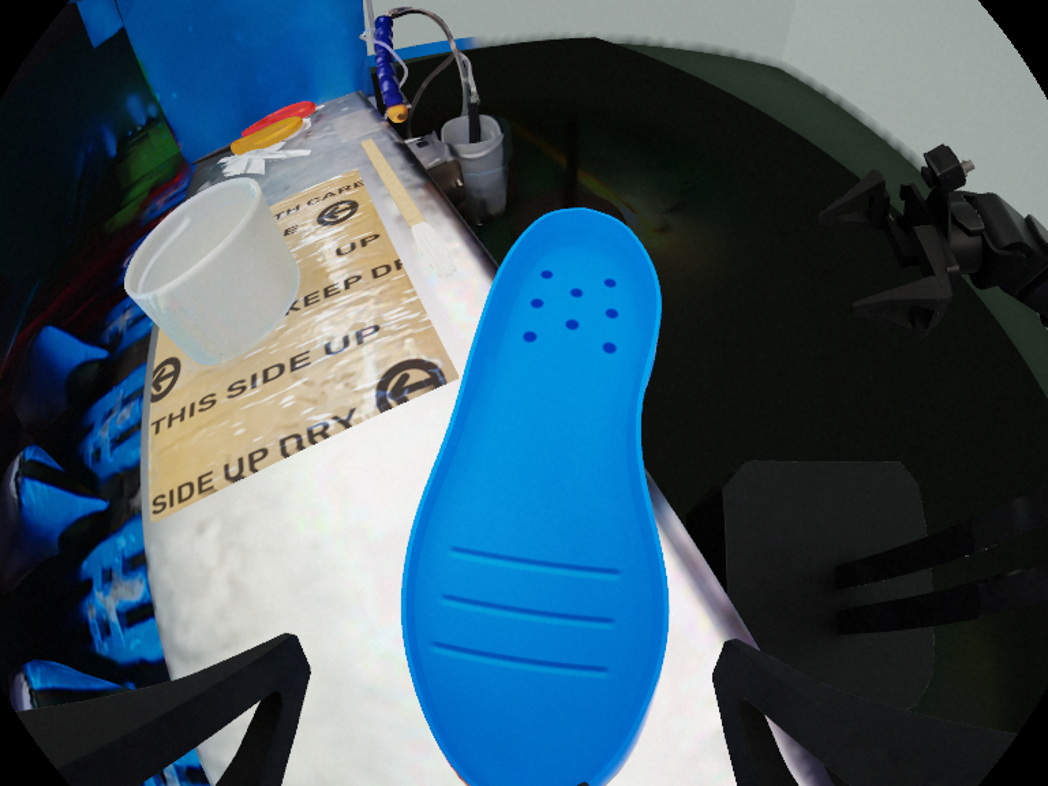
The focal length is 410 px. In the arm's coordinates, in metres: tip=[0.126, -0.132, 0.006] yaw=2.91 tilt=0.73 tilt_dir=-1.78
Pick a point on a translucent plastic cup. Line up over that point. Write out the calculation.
Translucent plastic cup: pixel (213, 309)
Where the gripper would land: (515, 655)
Offset right in the image ≈ -0.147 m
Offset up in the image ≈ 0.131 m
Image right, in the arm's axes = (cos(yaw), sin(yaw)) = (cos(2.91), sin(2.91)) = (-0.973, 0.230)
Image up, in the arm's axes = (-sin(yaw), cos(yaw)) = (-0.230, -0.973)
Move = offset right × image right + offset up × image up = -0.147 × (-0.973, 0.230) + 0.131 × (-0.230, -0.973) = (0.113, -0.161) m
Goal = tip + move = (0.126, -0.132) + (0.113, -0.161) = (0.239, -0.293) m
Length of the move = √(0.113² + (-0.161)²) = 0.197 m
Already lined up (within 0.02 m)? 0.197 ≥ 0.02, so no
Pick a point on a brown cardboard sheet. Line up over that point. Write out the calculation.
Brown cardboard sheet: pixel (358, 303)
Where the gripper would land: (515, 655)
Offset right in the image ≈ -0.084 m
Offset up in the image ≈ 0.158 m
Image right, in the arm's axes = (cos(yaw), sin(yaw)) = (cos(2.91), sin(2.91)) = (-0.973, 0.230)
Image up, in the arm's axes = (-sin(yaw), cos(yaw)) = (-0.230, -0.973)
Move = offset right × image right + offset up × image up = -0.084 × (-0.973, 0.230) + 0.158 × (-0.230, -0.973) = (0.045, -0.173) m
Goal = tip + move = (0.126, -0.132) + (0.045, -0.173) = (0.171, -0.305) m
Length of the move = √(0.045² + (-0.173)²) = 0.179 m
Already lined up (within 0.02 m)? 0.179 ≥ 0.02, so no
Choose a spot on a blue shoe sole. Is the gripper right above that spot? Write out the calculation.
Blue shoe sole: pixel (573, 314)
Where the gripper would land: (515, 655)
Offset right in the image ≈ 0.024 m
Offset up in the image ≈ 0.130 m
Image right, in the arm's axes = (cos(yaw), sin(yaw)) = (cos(2.91), sin(2.91)) = (-0.973, 0.230)
Image up, in the arm's axes = (-sin(yaw), cos(yaw)) = (-0.230, -0.973)
Move = offset right × image right + offset up × image up = 0.024 × (-0.973, 0.230) + 0.130 × (-0.230, -0.973) = (-0.053, -0.121) m
Goal = tip + move = (0.126, -0.132) + (-0.053, -0.121) = (0.073, -0.253) m
Length of the move = √((-0.053)² + (-0.121)²) = 0.132 m
Lined up (within 0.02 m)? 0.132 ≥ 0.02, so no
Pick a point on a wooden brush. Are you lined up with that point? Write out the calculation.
Wooden brush: pixel (411, 213)
Where the gripper would land: (515, 655)
Offset right in the image ≈ -0.068 m
Offset up in the image ≈ 0.234 m
Image right, in the arm's axes = (cos(yaw), sin(yaw)) = (cos(2.91), sin(2.91)) = (-0.973, 0.230)
Image up, in the arm's axes = (-sin(yaw), cos(yaw)) = (-0.230, -0.973)
Move = offset right × image right + offset up × image up = -0.068 × (-0.973, 0.230) + 0.234 × (-0.230, -0.973) = (0.012, -0.243) m
Goal = tip + move = (0.126, -0.132) + (0.012, -0.243) = (0.138, -0.375) m
Length of the move = √(0.012² + (-0.243)²) = 0.243 m
Lined up (within 0.02 m)? 0.243 ≥ 0.02, so no
